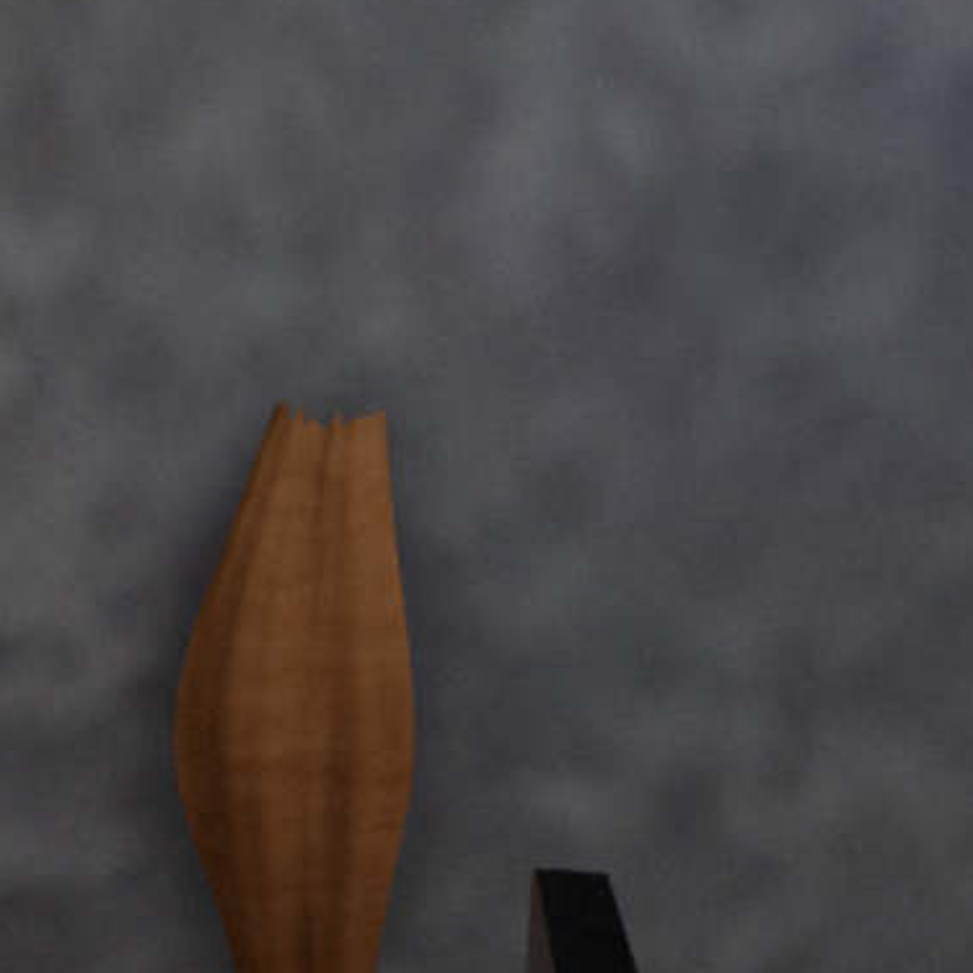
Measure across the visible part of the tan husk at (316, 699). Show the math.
True span ≈ 2.9 cm
Edges: (176, 699), (414, 699)
Apparent span = 414 - 176 = 238 px
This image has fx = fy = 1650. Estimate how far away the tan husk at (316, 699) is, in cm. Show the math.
Distance from the camera = focal length * true span / apparent span = 1650 * 2.9 / 238 = 20.1 cm
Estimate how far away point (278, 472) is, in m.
0.199
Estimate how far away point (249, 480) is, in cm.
20.1
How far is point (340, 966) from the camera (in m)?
0.206
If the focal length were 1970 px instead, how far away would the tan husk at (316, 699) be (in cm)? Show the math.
Distance from the camera = focal length * true span / apparent span = 1970 * 2.9 / 238 = 24.0 cm
